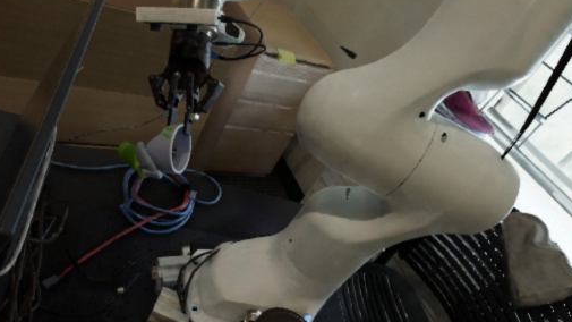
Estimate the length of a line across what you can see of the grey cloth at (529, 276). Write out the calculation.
Real size ≈ 17.2 cm
Endpoints: (505, 295), (562, 251)
Size in pixels = √((562 − 505)² + (295 − 251)²) = 72 px
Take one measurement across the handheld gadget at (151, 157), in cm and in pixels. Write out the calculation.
Real size ≈ 11.9 cm
Endpoints: (129, 166), (191, 143)
Size in pixels = √((191 − 129)² + (166 − 143)²) = 66 px
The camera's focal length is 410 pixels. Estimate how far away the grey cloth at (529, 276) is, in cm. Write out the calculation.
Depth = focal length × real size ÷ size in pixels = 410 × 17.2 ÷ 72 = 97.9 cm
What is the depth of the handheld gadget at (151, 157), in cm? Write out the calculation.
Depth = focal length × real size ÷ size in pixels = 410 × 11.9 ÷ 66 = 73.9 cm
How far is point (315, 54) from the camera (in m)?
1.723
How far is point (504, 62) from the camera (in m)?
0.365
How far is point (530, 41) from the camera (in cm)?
35.8
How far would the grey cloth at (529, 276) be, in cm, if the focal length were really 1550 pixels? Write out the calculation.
Depth = focal length × real size ÷ size in pixels = 1550 × 17.2 ÷ 72 = 370.3 cm
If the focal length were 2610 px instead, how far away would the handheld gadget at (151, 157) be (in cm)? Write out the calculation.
Depth = focal length × real size ÷ size in pixels = 2610 × 11.9 ÷ 66 = 470.6 cm
